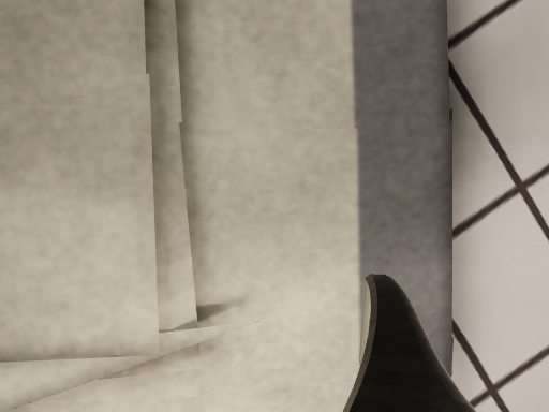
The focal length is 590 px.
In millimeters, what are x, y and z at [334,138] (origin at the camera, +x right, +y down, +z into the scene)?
(16, -18, 158)

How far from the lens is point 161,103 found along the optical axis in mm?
149

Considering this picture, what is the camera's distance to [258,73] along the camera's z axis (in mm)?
156

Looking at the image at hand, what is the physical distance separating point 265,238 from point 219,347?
3.2 cm

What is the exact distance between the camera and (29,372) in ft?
0.49

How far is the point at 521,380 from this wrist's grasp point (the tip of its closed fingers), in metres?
0.08

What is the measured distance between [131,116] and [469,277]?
0.360 feet

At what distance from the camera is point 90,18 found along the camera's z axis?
0.14 meters

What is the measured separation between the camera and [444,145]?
0.16 m

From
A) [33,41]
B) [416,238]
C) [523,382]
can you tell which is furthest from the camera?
[523,382]

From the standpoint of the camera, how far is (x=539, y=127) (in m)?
0.18

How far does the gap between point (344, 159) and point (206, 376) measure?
6.9 cm

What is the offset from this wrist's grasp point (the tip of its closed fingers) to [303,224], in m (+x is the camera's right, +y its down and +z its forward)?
(-0.035, -0.016, 0.044)

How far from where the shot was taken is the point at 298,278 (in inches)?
6.33

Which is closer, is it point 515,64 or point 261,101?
point 261,101

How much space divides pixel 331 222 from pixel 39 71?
0.271 ft

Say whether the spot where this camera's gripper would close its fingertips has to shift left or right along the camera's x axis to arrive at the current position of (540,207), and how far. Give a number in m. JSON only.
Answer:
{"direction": "right", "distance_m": 0.038}

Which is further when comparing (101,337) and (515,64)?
(515,64)

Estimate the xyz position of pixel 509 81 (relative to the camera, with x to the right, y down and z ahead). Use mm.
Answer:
(70, -37, 177)

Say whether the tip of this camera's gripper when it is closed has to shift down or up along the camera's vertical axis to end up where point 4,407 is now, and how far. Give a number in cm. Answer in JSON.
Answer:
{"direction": "down", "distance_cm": 3.0}

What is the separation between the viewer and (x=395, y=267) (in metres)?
0.16

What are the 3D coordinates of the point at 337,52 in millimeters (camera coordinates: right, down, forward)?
(17, -41, 158)

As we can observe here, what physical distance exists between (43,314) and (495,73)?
142 millimetres

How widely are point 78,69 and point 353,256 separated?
0.279 ft

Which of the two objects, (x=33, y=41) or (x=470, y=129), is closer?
(x=33, y=41)

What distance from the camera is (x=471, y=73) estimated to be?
176mm

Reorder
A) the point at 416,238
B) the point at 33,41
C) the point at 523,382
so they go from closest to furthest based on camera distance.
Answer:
the point at 33,41 → the point at 416,238 → the point at 523,382
